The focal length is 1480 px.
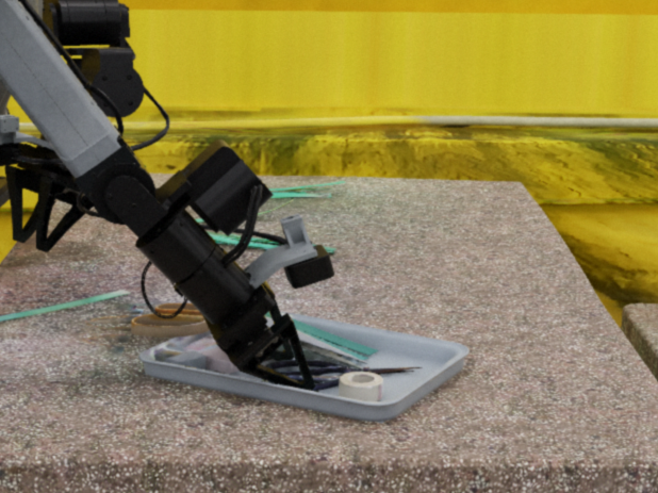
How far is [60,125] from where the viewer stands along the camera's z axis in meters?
1.313

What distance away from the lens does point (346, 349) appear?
1522 mm

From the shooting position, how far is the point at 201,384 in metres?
1.422

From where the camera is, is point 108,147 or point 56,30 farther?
point 56,30

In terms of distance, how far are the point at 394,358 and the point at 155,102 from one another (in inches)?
15.49

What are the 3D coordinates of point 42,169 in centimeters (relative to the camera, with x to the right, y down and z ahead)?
(-30.3, -8.1, 158.5)

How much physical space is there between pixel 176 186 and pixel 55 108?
130 millimetres

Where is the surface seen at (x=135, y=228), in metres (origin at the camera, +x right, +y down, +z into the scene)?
(-0.173, -0.016, 1.338)

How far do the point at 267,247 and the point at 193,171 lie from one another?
577mm

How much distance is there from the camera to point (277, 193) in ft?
7.363

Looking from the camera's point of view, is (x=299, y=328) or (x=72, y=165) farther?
(x=299, y=328)

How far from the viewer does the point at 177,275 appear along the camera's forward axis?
1374mm

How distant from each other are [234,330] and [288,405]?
0.283ft

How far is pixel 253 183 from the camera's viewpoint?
1.363 m

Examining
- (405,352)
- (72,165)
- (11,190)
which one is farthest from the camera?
(11,190)

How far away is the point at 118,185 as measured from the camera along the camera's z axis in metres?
1.325

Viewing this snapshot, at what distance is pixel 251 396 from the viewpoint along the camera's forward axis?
1.397 meters

